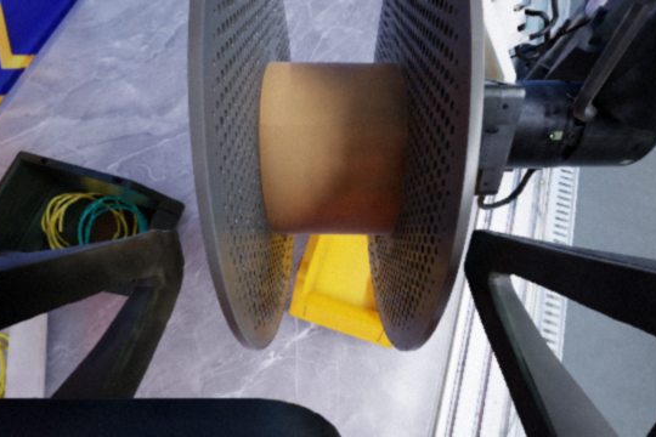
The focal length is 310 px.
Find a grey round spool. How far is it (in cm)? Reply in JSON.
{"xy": [266, 191], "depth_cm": 13.1}
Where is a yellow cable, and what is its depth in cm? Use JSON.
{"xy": [51, 230], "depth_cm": 34.6}
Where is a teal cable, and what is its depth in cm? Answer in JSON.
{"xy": [141, 219], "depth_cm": 36.8}
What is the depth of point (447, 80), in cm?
8.4
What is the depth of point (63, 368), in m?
0.36
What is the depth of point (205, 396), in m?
0.35
